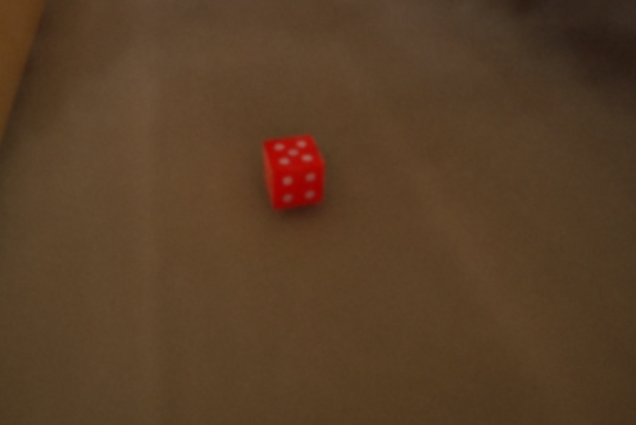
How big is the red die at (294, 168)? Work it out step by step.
True size ≈ 2.1 cm
Opposite edges: (290, 138), (299, 205)
Size in pixels = √((299 - 290)² + (205 - 138)²) = 68 px
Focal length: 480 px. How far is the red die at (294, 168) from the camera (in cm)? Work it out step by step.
Distance from the camera = focal length × true size / size in pixels = 480 × 2.1 / 68 = 14.8 cm
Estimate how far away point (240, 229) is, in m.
0.143
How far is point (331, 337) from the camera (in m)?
0.117
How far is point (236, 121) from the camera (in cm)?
18.3
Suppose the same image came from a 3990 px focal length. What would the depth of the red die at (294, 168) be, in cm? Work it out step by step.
Distance from the camera = focal length × true size / size in pixels = 3990 × 2.1 / 68 = 123.2 cm
